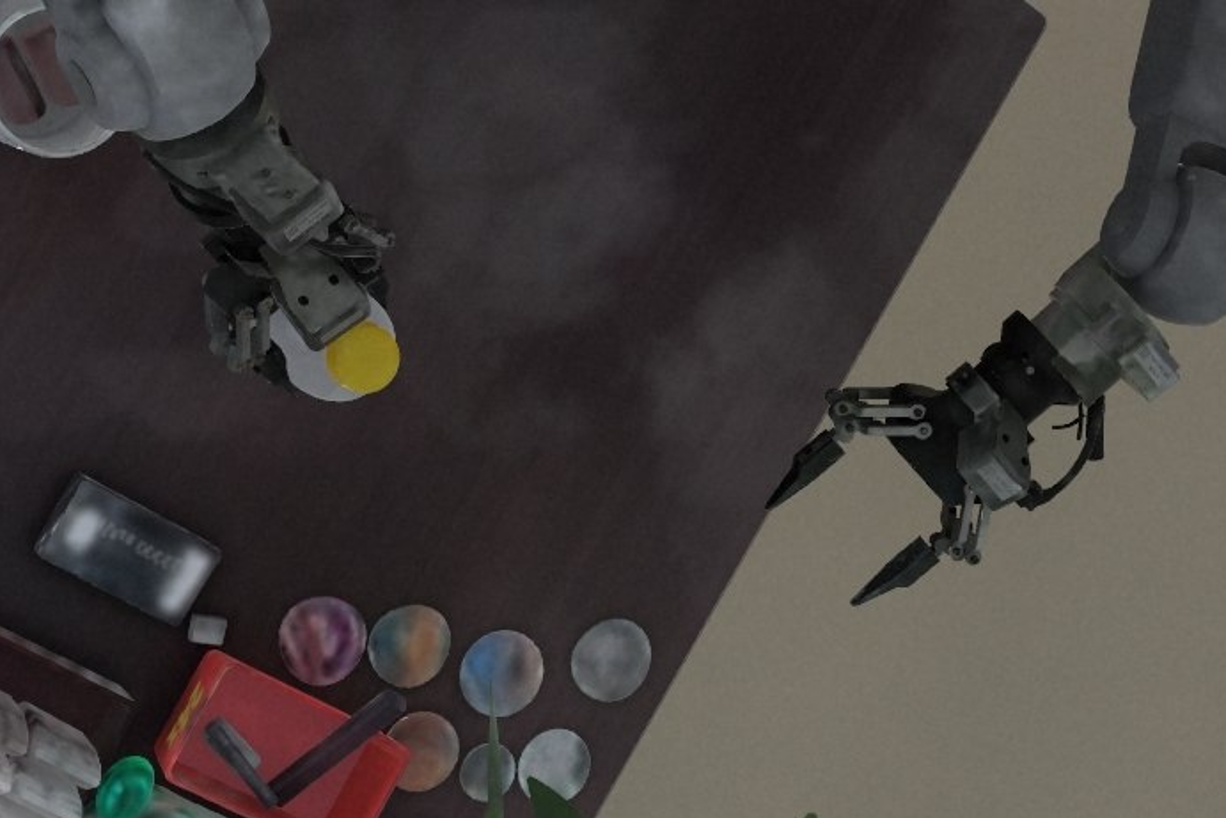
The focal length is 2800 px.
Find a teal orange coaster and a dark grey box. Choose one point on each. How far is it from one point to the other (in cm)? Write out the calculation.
Teal orange coaster: at (419, 637), depth: about 187.6 cm
Dark grey box: at (96, 526), depth: about 175.1 cm
Difference in the image plane: about 20.9 cm
Depth difference = 187.6 - 175.1 = 12.5 cm
Straight-line distance = sqrt(difference in the image plane^2 + depth difference^2) = sqrt(20.9^2 + 12.5^2) = 24.4 cm
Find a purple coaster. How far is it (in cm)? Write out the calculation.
Location: (320, 627)
Opposite edges: (296, 677), (345, 602)
Size in the image = sqrt((345 - 296)^2 + (677 - 602)^2) = 90 px
Physical size: about 5.9 cm
Depth = focal length * physical size / size in the image = 2800 * 5.9 / 90 = 183.6 cm
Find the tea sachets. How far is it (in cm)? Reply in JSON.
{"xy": [61, 758], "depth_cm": 171.9}
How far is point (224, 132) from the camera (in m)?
1.426
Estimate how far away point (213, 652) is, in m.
1.812
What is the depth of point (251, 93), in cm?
143.4
